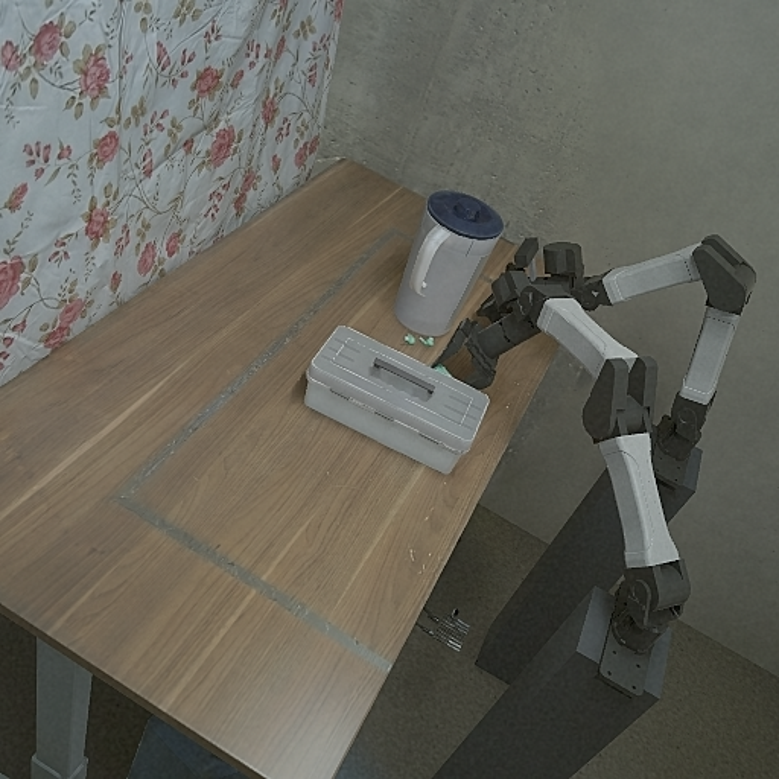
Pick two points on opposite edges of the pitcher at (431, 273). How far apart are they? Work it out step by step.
Real size: about 14.3 cm
Edges: (406, 264), (472, 288)
Apparent size = sqrt((472 - 406)^2 + (288 - 264)^2) = 70 px
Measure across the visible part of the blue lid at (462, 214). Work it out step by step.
Real size: about 15.4 cm
Edges: (429, 197), (500, 233)
Apparent size = sqrt((500 - 429)^2 + (233 - 197)^2) = 80 px
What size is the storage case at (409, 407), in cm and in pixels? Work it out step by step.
Real size: about 30.7 cm
Edges: (312, 359), (474, 439)
Apparent size = sqrt((474 - 312)^2 + (439 - 359)^2) = 181 px
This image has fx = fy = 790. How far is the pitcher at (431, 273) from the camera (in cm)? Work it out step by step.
Distance from the camera = focal length * real size / apparent size = 790 * 14.3 / 70 = 161.4 cm
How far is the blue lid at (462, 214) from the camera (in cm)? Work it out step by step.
Distance from the camera = focal length * real size / apparent size = 790 * 15.4 / 80 = 152.1 cm
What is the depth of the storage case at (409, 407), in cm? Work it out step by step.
Distance from the camera = focal length * real size / apparent size = 790 * 30.7 / 181 = 134.0 cm
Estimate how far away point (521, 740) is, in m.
1.389
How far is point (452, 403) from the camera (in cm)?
138.3
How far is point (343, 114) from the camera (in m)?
2.079
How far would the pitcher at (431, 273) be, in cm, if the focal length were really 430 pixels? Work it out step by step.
Distance from the camera = focal length * real size / apparent size = 430 * 14.3 / 70 = 87.8 cm
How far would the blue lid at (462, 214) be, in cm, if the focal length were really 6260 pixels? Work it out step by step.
Distance from the camera = focal length * real size / apparent size = 6260 * 15.4 / 80 = 1205.0 cm
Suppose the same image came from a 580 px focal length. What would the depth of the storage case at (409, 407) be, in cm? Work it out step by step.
Distance from the camera = focal length * real size / apparent size = 580 * 30.7 / 181 = 98.4 cm
